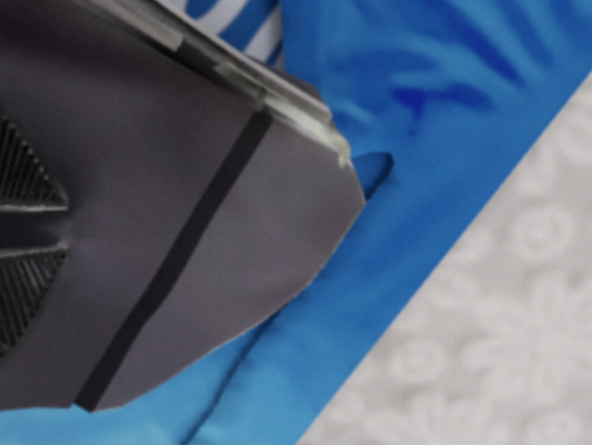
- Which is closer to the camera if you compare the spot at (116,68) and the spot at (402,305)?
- The spot at (116,68)
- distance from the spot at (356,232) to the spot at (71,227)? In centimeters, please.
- 18.1 cm
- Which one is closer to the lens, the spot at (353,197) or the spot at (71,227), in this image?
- The spot at (71,227)
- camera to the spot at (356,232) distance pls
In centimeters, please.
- 35.6 cm
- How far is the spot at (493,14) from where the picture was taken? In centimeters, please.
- 30.7 cm
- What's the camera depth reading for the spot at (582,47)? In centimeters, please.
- 31.7 cm
